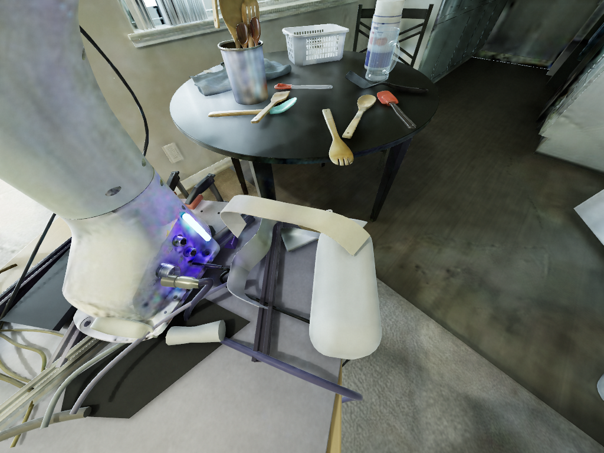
- What's farther from the viewpoint: the silver holder near (246, 63) or the white plastic basket near (294, 49)? Tell me briefly.
- The white plastic basket, I'd say.
- which one closer to camera, the surface at (340, 180) or the wooden utensil near (226, 9)? Answer in a sentence.
- The nearer one is the wooden utensil near (226, 9).
- What's the depth to the surface at (406, 88) (mm)? Answer in a sentence.
- I'd estimate 744 mm.
- Compute the depth of the surface at (111, 206) in camera coordinates. [mm] Answer in a sentence.
- Its depth is about 219 mm.
- Depth check: is the clear mug near (389, 35) in front of the surface at (338, 180) from the camera's point of view? True or false?
- True.
- How far apart, point to point, are the wooden utensil near (226, 9) and the white plastic basket near (294, 49) (mm)? Tell me briefly.
- Straight line: 379 mm.
